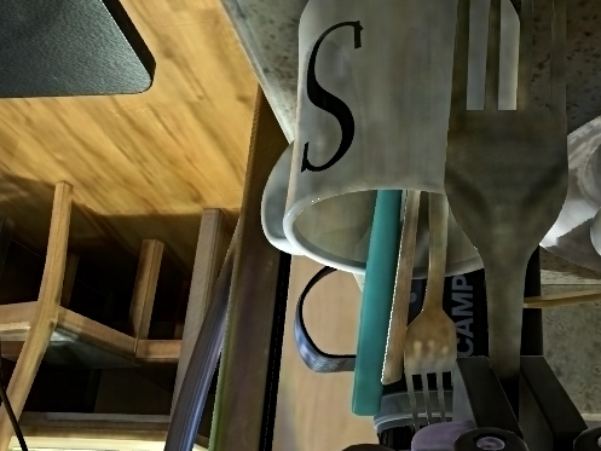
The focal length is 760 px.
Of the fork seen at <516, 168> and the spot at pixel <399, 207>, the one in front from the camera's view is the fork seen at <516, 168>.
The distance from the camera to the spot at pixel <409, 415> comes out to 40.7cm.
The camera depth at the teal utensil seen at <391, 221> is 32.9cm.
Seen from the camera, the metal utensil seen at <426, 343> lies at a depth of 34.7cm.
